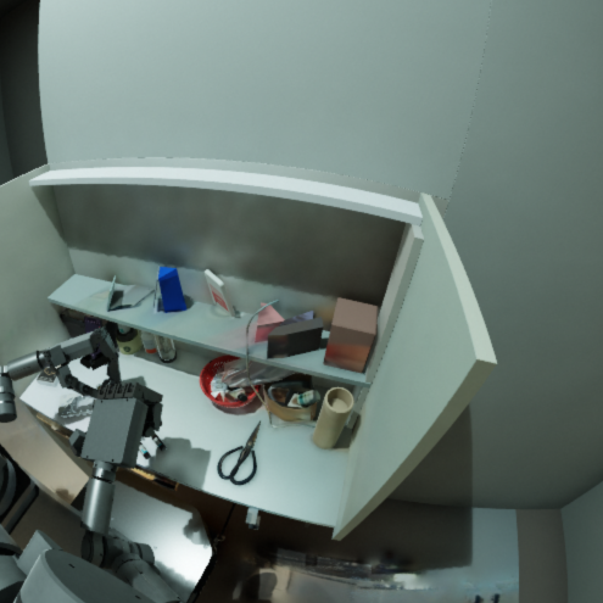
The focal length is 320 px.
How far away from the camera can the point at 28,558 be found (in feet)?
0.323

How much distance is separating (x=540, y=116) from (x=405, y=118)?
273 millimetres

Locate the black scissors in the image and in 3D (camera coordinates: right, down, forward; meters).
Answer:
(249,447), at (-0.130, 0.362, 0.737)

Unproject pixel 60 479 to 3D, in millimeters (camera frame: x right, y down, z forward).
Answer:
(-1281, 918, 1179)

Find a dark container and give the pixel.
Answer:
(282,340)

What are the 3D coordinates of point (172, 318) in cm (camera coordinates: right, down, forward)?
(-34.2, 4.2, 80.6)

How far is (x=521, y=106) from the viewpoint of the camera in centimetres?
42.5

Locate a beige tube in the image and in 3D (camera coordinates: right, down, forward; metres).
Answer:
(336, 412), at (0.075, 0.232, 0.646)

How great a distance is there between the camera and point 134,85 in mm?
547

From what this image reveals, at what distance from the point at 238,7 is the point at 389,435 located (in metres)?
0.790

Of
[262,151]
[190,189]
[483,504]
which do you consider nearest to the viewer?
[262,151]

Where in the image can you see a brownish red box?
(340, 346)

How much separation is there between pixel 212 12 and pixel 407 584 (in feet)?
6.695

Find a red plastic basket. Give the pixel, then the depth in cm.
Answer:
(205,384), 85.4 cm

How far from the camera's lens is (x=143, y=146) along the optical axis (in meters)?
0.636

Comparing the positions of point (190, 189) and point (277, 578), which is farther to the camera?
point (277, 578)

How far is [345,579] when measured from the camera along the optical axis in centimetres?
103.6

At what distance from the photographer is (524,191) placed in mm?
515

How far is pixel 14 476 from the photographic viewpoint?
1.093 feet

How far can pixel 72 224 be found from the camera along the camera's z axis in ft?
2.666

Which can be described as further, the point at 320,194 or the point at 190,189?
the point at 190,189

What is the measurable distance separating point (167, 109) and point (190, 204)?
233 mm
